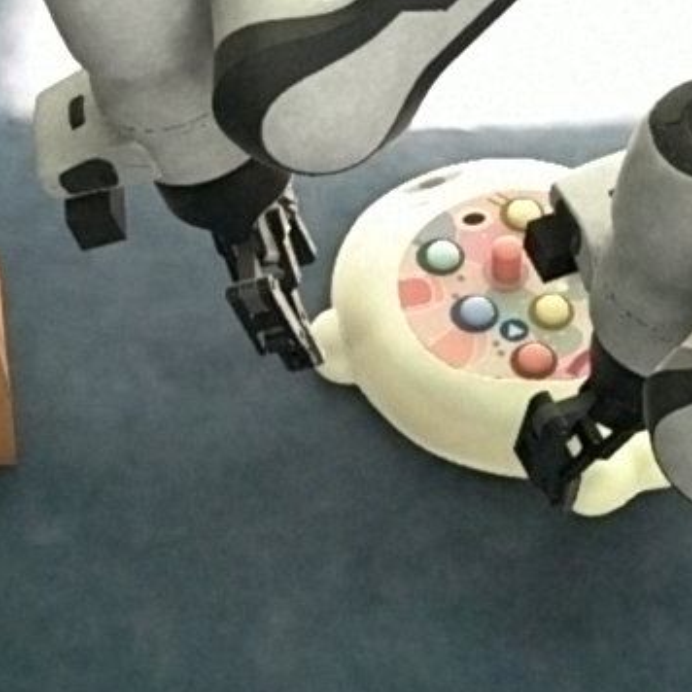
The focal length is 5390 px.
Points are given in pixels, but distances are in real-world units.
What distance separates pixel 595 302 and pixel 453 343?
0.20 meters

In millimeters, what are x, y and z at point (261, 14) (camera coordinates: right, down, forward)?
(-42, -163, 2652)

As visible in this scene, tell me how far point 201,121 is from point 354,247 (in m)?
0.25

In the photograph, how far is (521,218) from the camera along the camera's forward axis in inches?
117.14

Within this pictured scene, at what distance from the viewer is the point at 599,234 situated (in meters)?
2.74

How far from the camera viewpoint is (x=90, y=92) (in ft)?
9.24

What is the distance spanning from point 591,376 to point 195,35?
0.28 metres

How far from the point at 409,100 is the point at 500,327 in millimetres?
303

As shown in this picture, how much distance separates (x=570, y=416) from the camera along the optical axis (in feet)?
9.20

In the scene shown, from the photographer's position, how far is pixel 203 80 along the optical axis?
2751 mm

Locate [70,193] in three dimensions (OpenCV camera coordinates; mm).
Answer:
(-143, -80, 2812)

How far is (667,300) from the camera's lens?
2685 mm

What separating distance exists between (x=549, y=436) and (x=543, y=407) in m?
0.02

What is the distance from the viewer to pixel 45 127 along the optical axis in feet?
9.26

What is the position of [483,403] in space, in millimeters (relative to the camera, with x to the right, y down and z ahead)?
(74, 31, 2902)

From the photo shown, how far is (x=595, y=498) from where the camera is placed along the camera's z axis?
2875mm

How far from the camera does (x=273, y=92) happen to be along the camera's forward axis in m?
2.64
